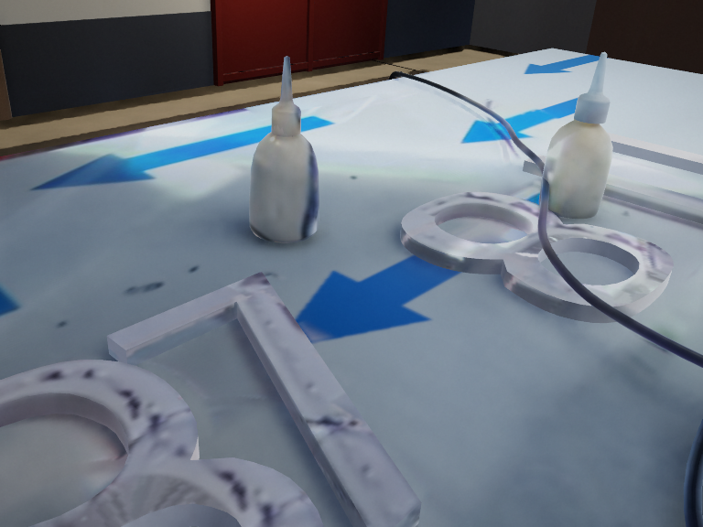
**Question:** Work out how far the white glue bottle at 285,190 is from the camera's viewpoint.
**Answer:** 14.8 inches

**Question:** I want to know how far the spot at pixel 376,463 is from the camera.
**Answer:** 8.9 inches

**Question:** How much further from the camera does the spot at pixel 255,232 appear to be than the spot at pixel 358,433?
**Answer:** 6.1 inches

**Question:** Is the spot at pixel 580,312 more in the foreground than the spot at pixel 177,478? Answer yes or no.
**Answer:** No

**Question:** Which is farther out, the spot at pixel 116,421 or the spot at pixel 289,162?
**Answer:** The spot at pixel 289,162

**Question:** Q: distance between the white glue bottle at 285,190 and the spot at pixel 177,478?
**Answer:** 7.7 inches

